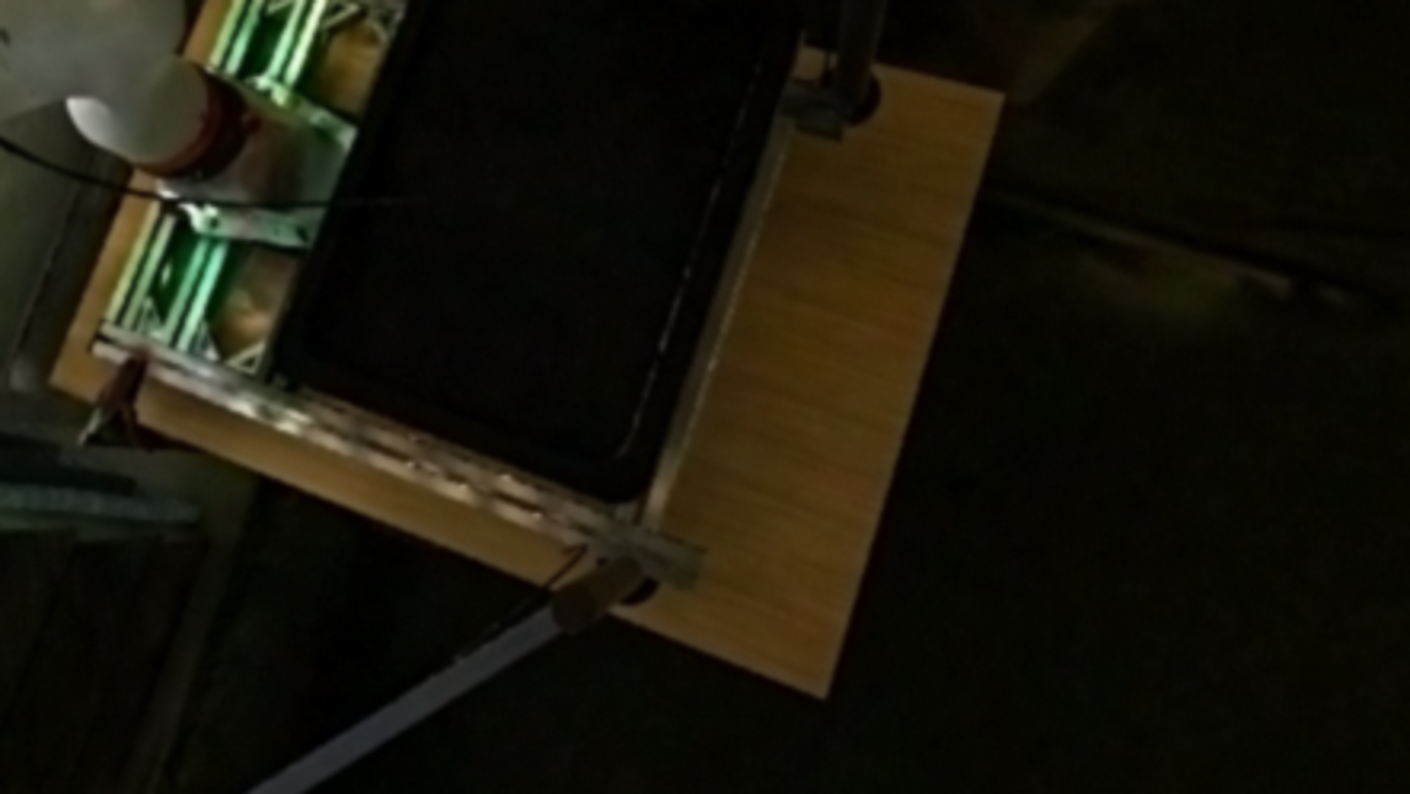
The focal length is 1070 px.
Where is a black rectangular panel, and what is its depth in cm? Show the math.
Pixel: (575, 266)
Edges: (357, 128), (730, 261)
Apparent span = √((730 - 357)² + (261 - 128)²) = 396 px
Physical span ≈ 37.0 cm
Distance from the camera = focal length × physical span / apparent span = 1070 × 37.0 / 396 = 100.0 cm
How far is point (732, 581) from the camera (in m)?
1.035
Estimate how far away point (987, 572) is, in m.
1.723
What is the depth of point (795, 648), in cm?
101.0
